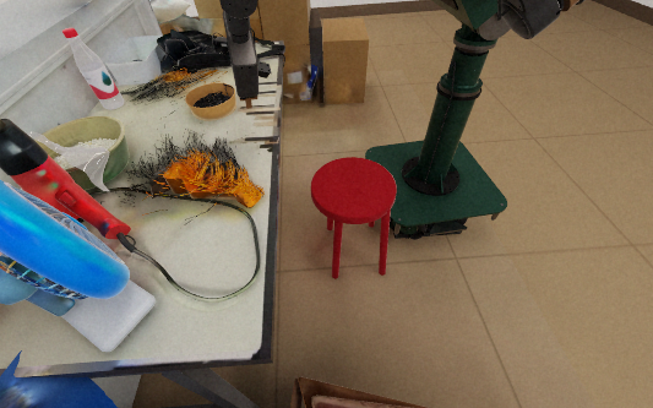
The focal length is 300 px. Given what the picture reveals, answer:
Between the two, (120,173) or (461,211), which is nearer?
(120,173)

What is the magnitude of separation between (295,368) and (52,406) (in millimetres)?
796

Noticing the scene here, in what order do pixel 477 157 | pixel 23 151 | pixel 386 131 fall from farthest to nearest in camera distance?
pixel 386 131, pixel 477 157, pixel 23 151

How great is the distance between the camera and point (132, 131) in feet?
2.65

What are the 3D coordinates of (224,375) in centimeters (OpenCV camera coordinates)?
(-37.0, 61.5, 107.8)

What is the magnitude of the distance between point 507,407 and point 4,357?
51.00 inches

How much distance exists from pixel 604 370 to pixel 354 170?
1.10 m

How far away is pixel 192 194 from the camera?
2.025 ft

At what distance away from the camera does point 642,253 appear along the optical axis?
4.533 feet

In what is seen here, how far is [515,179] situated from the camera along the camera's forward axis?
169.0cm

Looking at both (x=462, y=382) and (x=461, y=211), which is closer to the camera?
(x=462, y=382)

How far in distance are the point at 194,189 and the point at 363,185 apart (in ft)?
2.01

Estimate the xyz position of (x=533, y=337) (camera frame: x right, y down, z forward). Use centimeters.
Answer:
(76.6, 49.3, 115.7)

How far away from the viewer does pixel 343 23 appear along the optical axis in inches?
82.63

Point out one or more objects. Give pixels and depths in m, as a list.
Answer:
- red heat gun [23, 157]: 0.473 m
- red stool [351, 188]: 1.063 m
- white open box [128, 53]: 1.054 m
- blue desk fan [7, 233]: 0.296 m
- brown carton [346, 48]: 1.934 m

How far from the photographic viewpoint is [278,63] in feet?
3.52

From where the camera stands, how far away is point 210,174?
670mm

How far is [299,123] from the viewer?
209.4 centimetres
